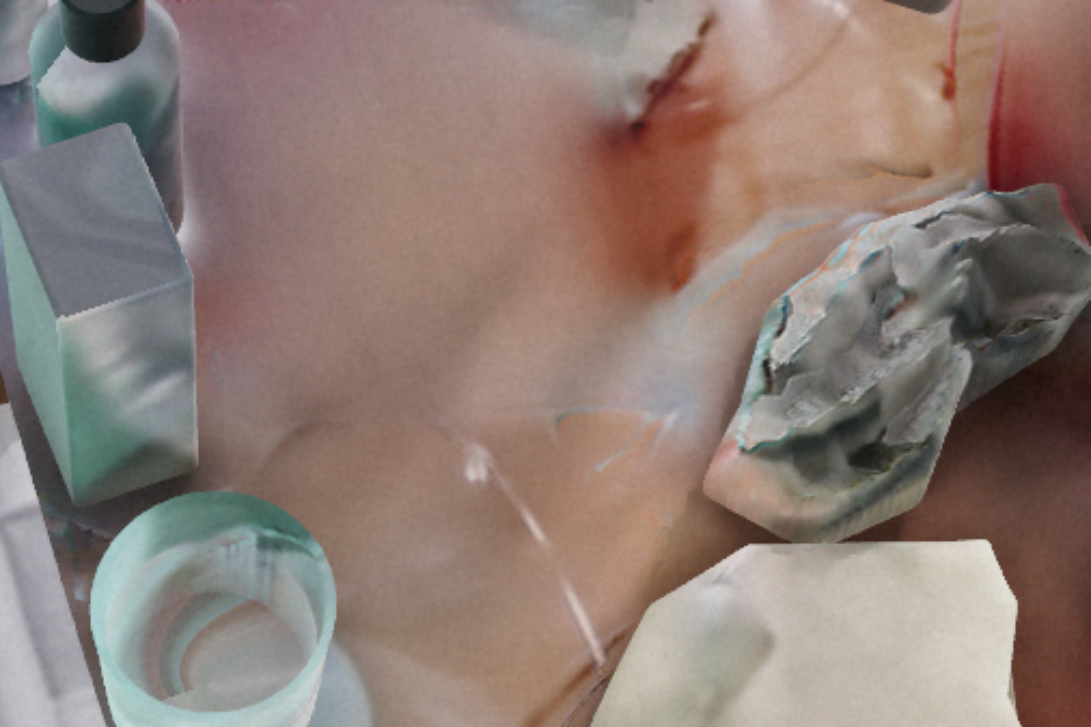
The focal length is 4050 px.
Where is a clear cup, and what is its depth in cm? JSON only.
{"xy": [227, 626], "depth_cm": 89.2}
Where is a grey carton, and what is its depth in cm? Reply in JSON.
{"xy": [104, 257], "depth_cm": 82.3}
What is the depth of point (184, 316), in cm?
83.4
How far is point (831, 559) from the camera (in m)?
0.886
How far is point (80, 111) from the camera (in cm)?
85.1
